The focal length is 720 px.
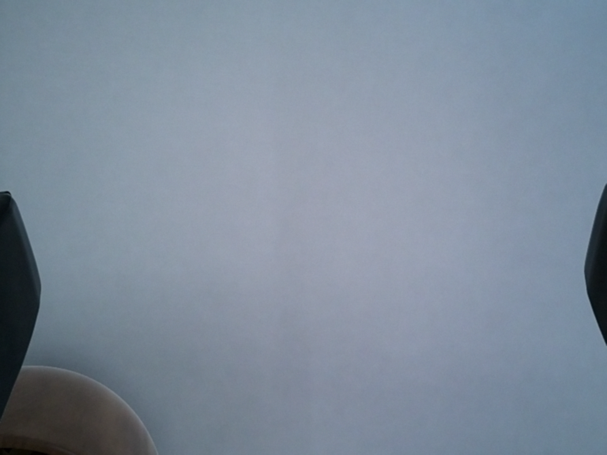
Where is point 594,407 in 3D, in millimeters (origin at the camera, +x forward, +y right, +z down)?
(277, 111, 69)

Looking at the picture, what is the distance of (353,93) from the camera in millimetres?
253

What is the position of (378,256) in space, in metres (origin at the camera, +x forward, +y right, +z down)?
(0.255, 0.027, 0.010)

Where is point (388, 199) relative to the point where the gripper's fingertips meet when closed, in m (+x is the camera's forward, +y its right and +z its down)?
(0.128, 0.028, -0.010)

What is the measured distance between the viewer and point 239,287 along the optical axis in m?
0.243

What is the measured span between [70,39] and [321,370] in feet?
0.449

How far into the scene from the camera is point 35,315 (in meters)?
0.128

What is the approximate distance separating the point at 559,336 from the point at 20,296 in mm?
211

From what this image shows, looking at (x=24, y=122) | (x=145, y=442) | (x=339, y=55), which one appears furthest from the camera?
(x=339, y=55)

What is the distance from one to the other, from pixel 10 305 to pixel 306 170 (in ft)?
0.471

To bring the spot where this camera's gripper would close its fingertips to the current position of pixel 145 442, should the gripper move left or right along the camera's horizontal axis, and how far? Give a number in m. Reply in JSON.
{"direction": "left", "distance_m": 0.043}

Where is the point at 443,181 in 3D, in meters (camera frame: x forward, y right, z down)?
(0.261, 0.051, -0.017)

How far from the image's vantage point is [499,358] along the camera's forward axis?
26.7cm

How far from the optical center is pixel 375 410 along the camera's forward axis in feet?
0.837

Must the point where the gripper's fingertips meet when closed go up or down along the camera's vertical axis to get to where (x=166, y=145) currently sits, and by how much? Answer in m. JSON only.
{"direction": "up", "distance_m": 0.027}

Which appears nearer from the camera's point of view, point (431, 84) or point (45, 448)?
point (45, 448)

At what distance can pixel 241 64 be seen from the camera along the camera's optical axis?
243mm

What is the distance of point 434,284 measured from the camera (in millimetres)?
260

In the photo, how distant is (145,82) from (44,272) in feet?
0.226

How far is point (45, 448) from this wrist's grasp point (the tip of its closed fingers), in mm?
76

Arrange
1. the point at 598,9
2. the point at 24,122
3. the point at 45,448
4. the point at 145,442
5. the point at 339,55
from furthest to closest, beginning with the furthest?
the point at 598,9 > the point at 339,55 > the point at 24,122 > the point at 145,442 > the point at 45,448

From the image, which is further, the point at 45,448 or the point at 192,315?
the point at 192,315

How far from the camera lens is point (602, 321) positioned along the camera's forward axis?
12.5 centimetres

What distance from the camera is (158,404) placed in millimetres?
237

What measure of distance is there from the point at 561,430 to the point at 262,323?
12.3 cm

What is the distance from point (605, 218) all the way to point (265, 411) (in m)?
0.153
